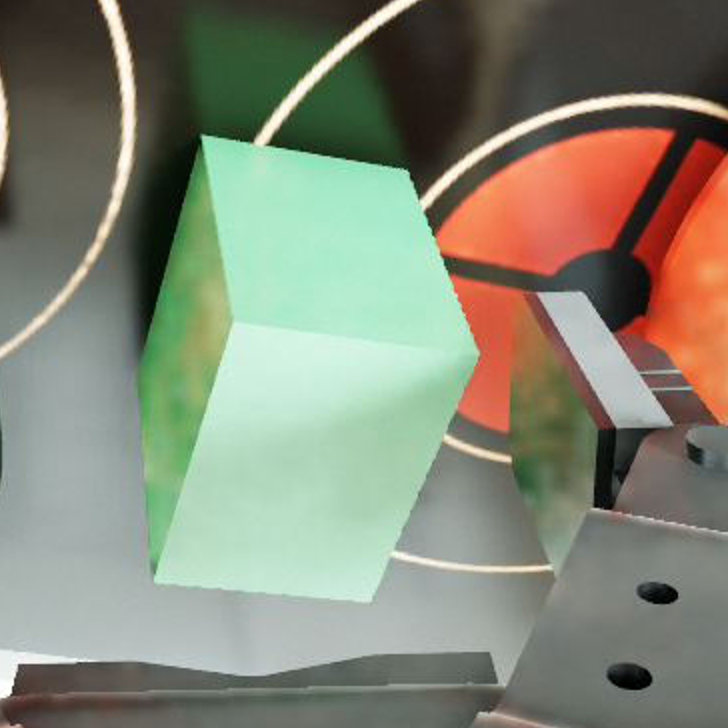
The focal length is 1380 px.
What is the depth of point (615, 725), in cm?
7.3
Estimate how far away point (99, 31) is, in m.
0.157
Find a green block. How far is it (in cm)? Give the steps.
Pixel: (303, 477)
Endpoints: (269, 593), (343, 160)
Span in the image = √((343 − 269)² + (593 − 160)²) = 439 px
True span ≈ 5.2 cm
Depth = focal length × true span ÷ span in the image = 1380 × 5.2 ÷ 439 = 16.3 cm
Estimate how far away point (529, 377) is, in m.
0.147
